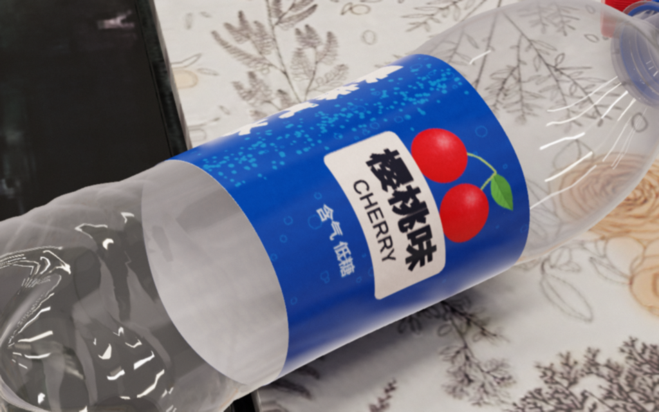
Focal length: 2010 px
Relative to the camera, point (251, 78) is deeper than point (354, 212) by 13.9 cm.
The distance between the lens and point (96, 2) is 63.1 cm.
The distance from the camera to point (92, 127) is 57.6 cm.
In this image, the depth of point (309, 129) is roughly 47.4 cm.
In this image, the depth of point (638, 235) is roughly 54.2 cm.
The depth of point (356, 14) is 63.2 cm.
